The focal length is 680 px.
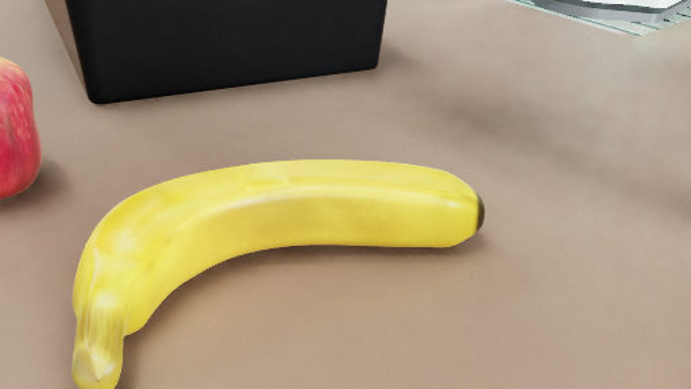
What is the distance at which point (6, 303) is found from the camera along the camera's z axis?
0.283 metres

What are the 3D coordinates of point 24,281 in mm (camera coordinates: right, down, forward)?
(-140, 38, 296)

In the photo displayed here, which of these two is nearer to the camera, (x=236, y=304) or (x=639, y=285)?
(x=236, y=304)

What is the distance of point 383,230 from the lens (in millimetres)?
316

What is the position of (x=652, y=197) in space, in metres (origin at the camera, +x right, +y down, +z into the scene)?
(0.175, 0.002, 0.387)

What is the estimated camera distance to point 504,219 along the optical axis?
359 millimetres

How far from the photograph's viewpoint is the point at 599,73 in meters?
0.571

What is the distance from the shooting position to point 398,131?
45.0 cm

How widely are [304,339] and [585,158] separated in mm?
243

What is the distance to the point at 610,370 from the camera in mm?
264

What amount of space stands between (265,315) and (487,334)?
93 mm

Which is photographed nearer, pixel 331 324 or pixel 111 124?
pixel 331 324

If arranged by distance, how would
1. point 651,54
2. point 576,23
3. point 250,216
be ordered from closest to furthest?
point 250,216 → point 651,54 → point 576,23

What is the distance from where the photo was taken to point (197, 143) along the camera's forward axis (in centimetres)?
42.1

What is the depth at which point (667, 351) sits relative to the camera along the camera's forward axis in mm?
275

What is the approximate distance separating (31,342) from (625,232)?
0.935 feet

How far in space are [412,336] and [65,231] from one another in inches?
6.98
